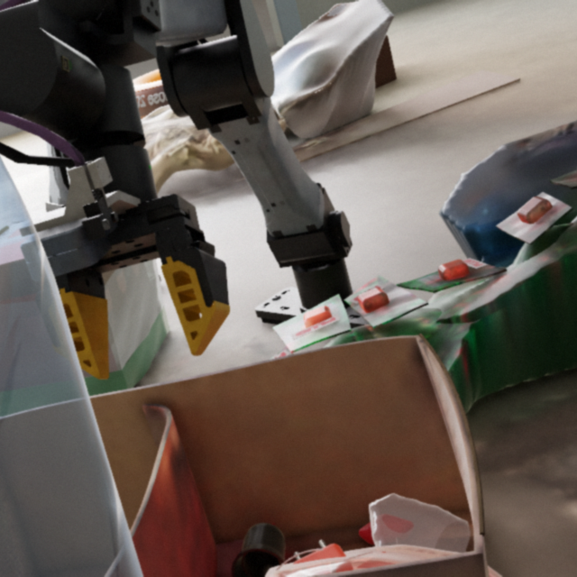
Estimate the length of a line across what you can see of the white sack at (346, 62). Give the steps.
True span ≈ 26.0 cm
Edge pixels: (279, 115), (387, 31)
Apparent span = √((387 - 279)² + (115 - 31)²) = 137 px
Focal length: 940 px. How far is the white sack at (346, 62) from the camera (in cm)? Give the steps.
Depth = focal length · true span / apparent span = 940 · 26.0 / 137 = 178.4 cm
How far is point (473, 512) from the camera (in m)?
0.485
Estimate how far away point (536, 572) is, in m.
0.646
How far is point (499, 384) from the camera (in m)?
0.863
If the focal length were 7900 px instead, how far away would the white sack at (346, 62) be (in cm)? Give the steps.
Depth = focal length · true span / apparent span = 7900 · 26.0 / 137 = 1499.3 cm
